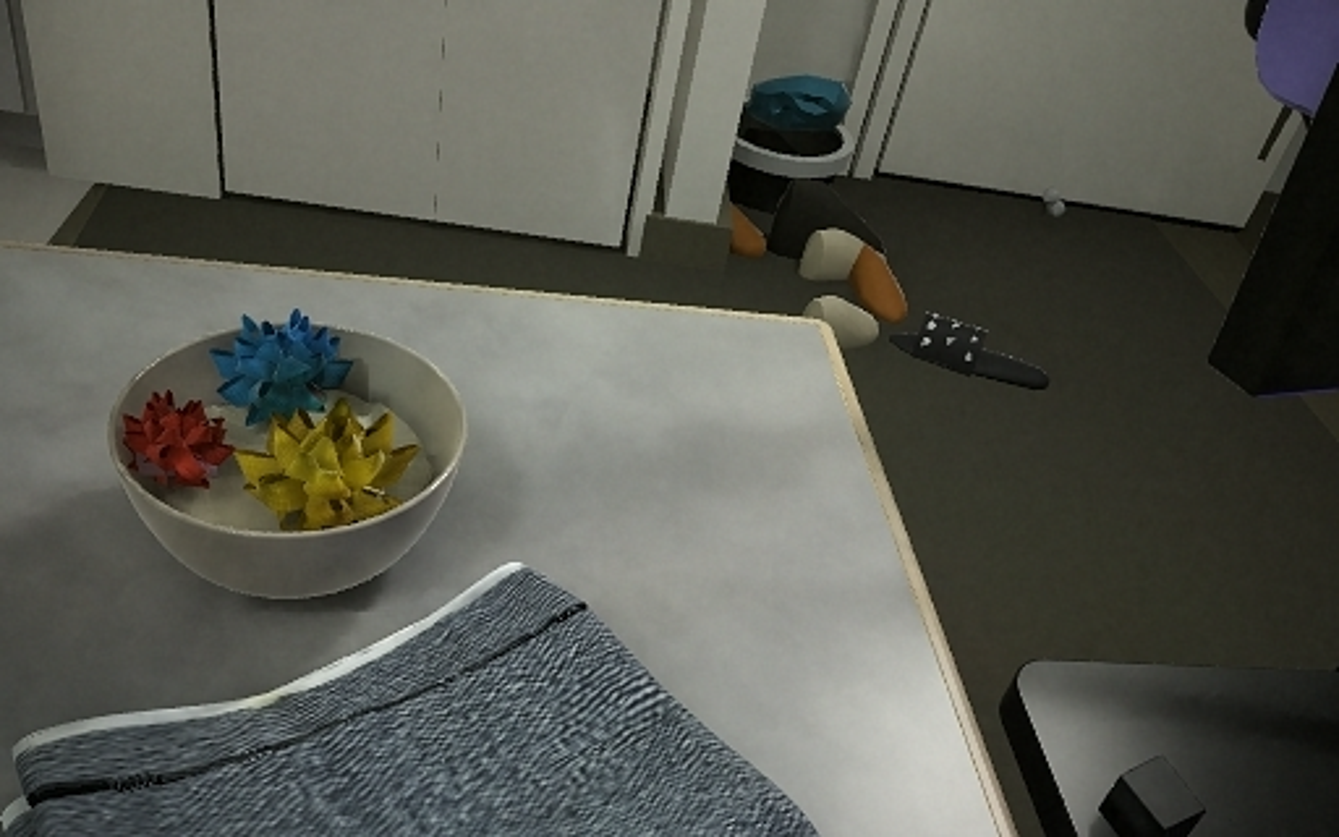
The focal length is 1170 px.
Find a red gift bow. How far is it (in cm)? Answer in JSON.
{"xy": [184, 451], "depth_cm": 49.8}
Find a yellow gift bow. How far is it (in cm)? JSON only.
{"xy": [302, 466], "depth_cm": 48.2}
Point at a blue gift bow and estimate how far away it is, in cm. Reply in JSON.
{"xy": [273, 370], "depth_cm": 53.8}
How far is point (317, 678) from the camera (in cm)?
48.1
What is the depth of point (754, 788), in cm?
44.1
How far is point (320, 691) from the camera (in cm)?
47.3
